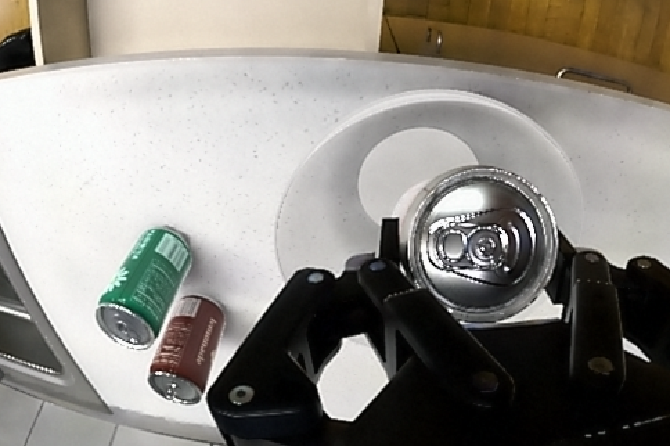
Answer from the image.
| the red soda can near (194, 346) distance along gripper axis | 97 mm |
| TCP approach offset of the green soda can near (141, 281) | 74 mm |
| the green soda can near (141, 281) in-plane fingertip correction | Left by 226 mm and down by 77 mm |
| in-plane offset from the gripper's centerline to the red soda can near (194, 346) | Left by 211 mm and down by 161 mm |
